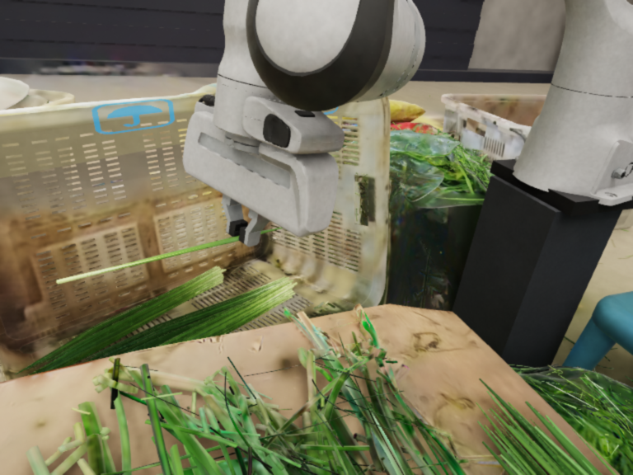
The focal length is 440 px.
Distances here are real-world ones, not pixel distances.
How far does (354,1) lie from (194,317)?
0.687 m

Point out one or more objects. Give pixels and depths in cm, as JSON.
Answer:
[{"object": "clear plastic bag", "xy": [414, 185], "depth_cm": 80.4}, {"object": "chive stalk", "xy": [106, 270], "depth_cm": 37.8}]

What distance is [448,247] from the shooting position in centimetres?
82.8

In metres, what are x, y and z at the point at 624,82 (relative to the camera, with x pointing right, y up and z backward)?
(0.401, 0.202, -0.573)

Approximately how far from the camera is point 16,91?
908mm

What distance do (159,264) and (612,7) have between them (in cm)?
88.2

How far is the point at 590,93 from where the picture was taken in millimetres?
592

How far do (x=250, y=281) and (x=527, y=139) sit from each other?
0.639 metres

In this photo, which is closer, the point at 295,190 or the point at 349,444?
the point at 349,444

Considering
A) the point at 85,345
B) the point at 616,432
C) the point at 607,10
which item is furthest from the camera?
the point at 85,345

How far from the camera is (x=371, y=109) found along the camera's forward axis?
0.798 metres

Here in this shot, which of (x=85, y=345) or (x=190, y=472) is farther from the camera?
(x=85, y=345)

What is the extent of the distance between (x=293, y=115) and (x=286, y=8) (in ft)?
0.408

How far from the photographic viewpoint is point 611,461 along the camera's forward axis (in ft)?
1.589

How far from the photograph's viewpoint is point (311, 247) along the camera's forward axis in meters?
1.029

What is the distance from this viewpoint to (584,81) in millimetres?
587

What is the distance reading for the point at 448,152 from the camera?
0.878m

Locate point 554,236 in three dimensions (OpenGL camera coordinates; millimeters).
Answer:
(351, 2, -651)
